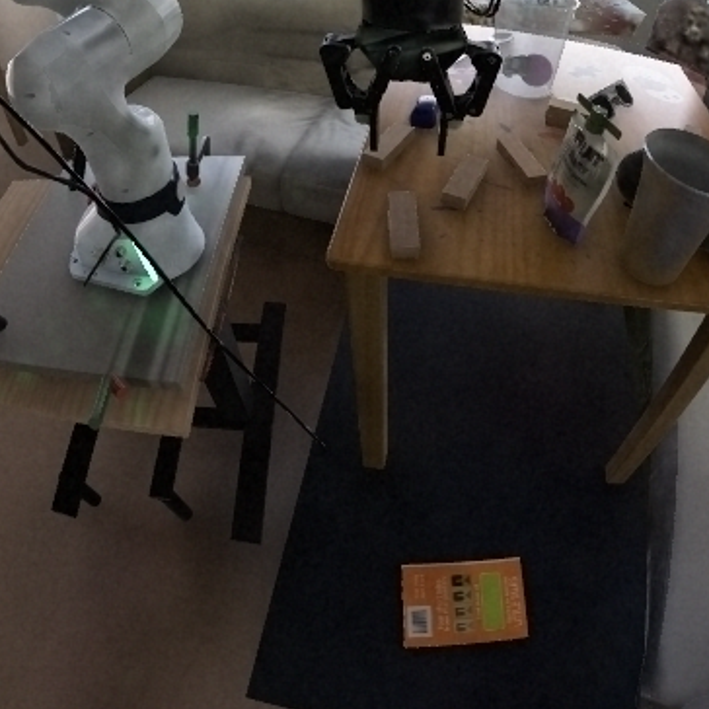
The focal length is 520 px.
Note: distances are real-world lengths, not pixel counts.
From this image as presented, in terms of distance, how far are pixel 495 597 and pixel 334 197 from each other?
3.680 ft

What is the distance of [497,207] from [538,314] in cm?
64.8

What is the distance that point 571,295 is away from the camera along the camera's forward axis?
42.8 centimetres

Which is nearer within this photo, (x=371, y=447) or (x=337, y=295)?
(x=371, y=447)

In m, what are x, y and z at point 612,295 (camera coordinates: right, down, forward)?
(0.227, -0.045, 0.420)

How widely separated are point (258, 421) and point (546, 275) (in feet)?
3.013

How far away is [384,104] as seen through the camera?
1.962 ft

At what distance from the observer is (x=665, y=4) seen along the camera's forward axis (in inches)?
49.77

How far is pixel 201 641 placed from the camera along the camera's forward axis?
43.97 inches

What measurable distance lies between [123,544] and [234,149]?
1.219 meters

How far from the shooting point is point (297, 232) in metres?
1.654

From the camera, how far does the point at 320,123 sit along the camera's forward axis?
5.287 feet

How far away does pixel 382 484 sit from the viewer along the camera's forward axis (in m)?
0.888

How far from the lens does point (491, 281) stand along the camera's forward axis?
43.3 cm

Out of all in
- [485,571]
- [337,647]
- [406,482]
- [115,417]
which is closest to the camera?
[115,417]

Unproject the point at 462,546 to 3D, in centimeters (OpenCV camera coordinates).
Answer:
(17.4, 32.4, 82.3)

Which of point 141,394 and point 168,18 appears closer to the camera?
point 168,18
